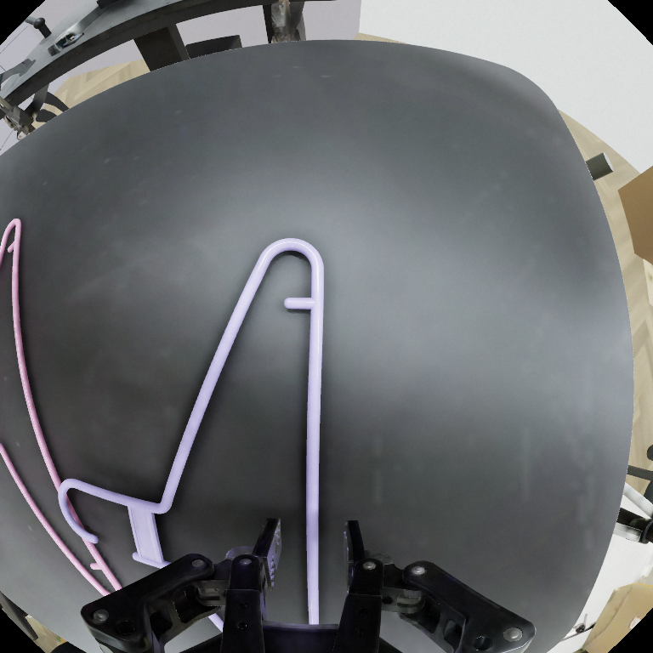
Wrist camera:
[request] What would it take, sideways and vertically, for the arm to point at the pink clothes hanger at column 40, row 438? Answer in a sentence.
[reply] To face the pink clothes hanger at column 40, row 438 head-on, the hand should translate 0.22 m left and 0.02 m up.
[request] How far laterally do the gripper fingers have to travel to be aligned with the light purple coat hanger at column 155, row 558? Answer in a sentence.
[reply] Relative to the jaws, the side-to-side position of the light purple coat hanger at column 155, row 558 is 0.11 m left.
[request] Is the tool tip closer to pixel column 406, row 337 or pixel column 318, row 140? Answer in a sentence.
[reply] When pixel column 406, row 337 and pixel column 318, row 140 are compared by distance to the fingertips, the closer is pixel column 406, row 337.
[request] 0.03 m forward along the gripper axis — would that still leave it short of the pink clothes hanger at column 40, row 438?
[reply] no
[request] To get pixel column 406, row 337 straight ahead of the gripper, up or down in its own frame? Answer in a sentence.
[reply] In the tool frame, the vertical direction toward pixel column 406, row 337 is up.
